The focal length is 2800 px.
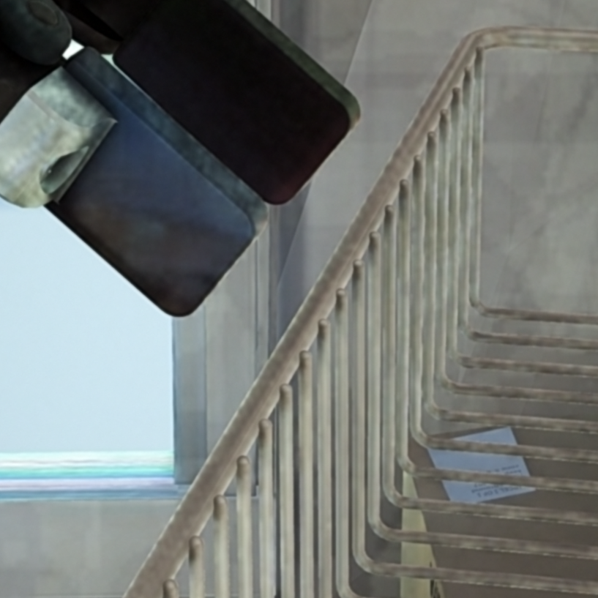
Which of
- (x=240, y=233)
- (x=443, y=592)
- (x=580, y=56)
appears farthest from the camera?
(x=580, y=56)

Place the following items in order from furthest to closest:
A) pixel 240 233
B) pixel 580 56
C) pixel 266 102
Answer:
pixel 580 56 → pixel 266 102 → pixel 240 233

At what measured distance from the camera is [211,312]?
194.1cm

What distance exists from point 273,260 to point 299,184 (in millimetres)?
1417

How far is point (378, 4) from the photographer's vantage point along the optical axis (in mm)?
1873

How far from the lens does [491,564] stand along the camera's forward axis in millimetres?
1625

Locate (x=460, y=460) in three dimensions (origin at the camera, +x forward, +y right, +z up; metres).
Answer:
(1.734, 0.100, -0.100)

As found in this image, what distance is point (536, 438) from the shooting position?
1.75 metres

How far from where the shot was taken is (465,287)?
61.3 centimetres

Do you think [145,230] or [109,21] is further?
[109,21]

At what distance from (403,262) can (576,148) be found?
1.39 metres

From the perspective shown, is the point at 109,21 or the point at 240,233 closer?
the point at 240,233

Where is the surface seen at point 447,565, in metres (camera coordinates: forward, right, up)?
(1.631, 0.087, -0.155)

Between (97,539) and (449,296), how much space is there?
1.43 metres

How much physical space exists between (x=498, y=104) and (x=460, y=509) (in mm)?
1374

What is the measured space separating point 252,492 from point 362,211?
1489 mm

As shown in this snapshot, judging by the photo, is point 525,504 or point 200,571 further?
point 525,504

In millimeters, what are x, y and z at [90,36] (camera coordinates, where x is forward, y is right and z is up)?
(458, -34, 43)

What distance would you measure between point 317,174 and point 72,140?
152.7 cm

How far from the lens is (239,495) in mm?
431

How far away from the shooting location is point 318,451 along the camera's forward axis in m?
0.49

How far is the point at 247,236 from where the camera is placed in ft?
1.33

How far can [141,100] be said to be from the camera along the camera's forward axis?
0.41 metres
